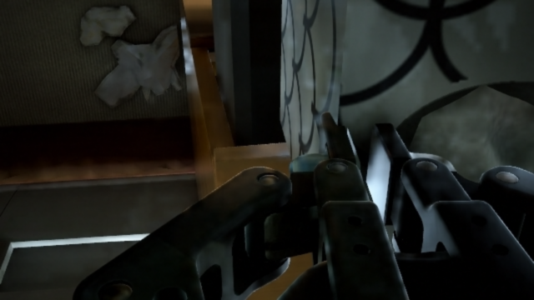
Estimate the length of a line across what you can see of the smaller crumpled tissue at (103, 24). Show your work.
Real span ≈ 10.3 cm
Edges: (81, 28), (133, 21)
Span in pixels = √((133 - 81)² + (28 - 21)²) = 52 px
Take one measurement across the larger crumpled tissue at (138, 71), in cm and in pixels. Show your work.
Real span ≈ 12.5 cm
Edges: (131, 43), (147, 102)
Span in pixels = √((147 - 131)² + (102 - 43)²) = 61 px
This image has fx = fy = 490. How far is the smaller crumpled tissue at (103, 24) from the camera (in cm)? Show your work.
Distance from the camera = focal length · real span / span in pixels = 490 · 10.3 / 52 = 97.1 cm
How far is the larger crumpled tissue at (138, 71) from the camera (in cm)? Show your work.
Distance from the camera = focal length · real span / span in pixels = 490 · 12.5 / 61 = 100.4 cm
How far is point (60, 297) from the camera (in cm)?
79.7
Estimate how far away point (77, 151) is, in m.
1.149
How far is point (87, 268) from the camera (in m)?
0.946
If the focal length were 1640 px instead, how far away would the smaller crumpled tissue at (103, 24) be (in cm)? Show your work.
Distance from the camera = focal length · real span / span in pixels = 1640 · 10.3 / 52 = 324.8 cm
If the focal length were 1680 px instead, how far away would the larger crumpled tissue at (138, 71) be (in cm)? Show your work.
Distance from the camera = focal length · real span / span in pixels = 1680 · 12.5 / 61 = 344.3 cm
